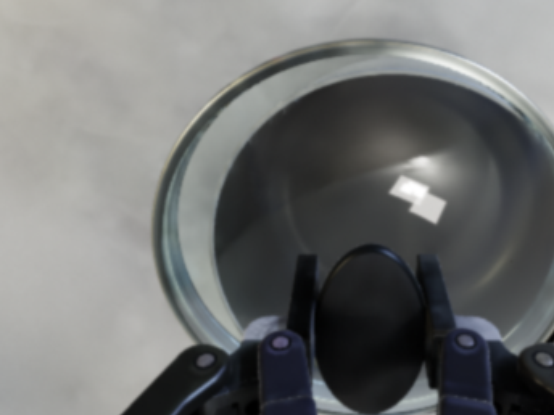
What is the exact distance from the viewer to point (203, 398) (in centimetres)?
13.1

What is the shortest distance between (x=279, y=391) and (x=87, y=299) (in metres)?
0.276

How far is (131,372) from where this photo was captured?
0.386 metres

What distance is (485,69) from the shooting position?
6.22 inches

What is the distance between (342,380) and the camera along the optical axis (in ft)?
0.552

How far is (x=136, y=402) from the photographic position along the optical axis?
0.128 meters

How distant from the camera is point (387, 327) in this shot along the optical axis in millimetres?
155

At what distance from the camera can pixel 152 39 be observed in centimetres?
29.3

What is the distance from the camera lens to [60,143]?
334mm

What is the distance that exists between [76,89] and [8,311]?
0.554 ft

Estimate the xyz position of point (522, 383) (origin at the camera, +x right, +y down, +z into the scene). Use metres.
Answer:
(0.062, 0.043, 0.127)

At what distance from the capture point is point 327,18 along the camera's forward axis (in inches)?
10.38

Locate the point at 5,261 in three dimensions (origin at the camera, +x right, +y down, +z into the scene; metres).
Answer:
(-0.175, 0.031, 0.377)

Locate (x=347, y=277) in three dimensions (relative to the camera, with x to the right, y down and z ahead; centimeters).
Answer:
(2.1, 1.9, 15.1)

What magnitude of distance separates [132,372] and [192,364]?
10.62 inches
